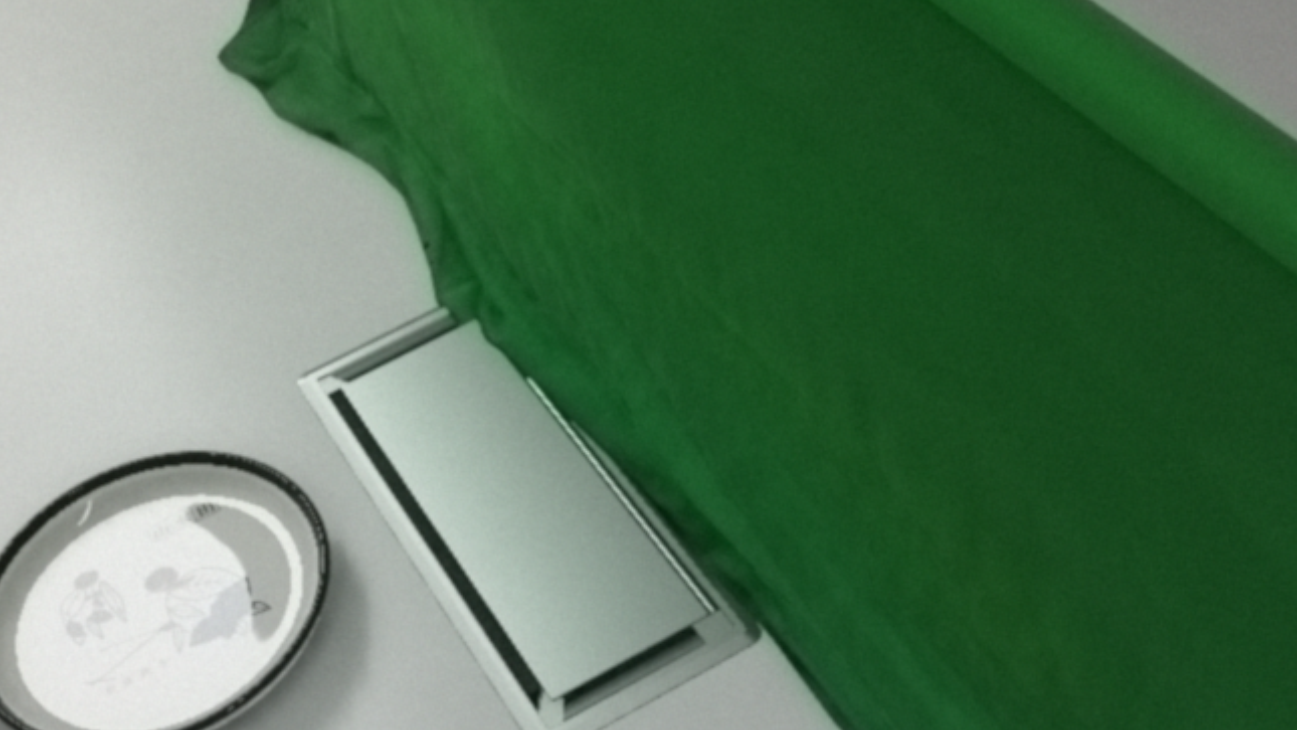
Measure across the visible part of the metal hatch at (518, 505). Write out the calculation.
Physical size: about 9.9 cm
Edges: (436, 560), (593, 456)
Size in the image = sqrt((593 - 436)^2 + (560 - 456)^2) = 188 px
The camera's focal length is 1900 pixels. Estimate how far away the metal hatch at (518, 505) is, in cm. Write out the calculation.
Distance = focal length * physical size / size in the image = 1900 * 9.9 / 188 = 100.1 cm
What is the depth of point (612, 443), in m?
0.980
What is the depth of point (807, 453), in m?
0.780
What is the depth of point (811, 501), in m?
0.794
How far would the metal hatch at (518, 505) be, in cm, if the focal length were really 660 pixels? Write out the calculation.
Distance = focal length * physical size / size in the image = 660 * 9.9 / 188 = 34.8 cm
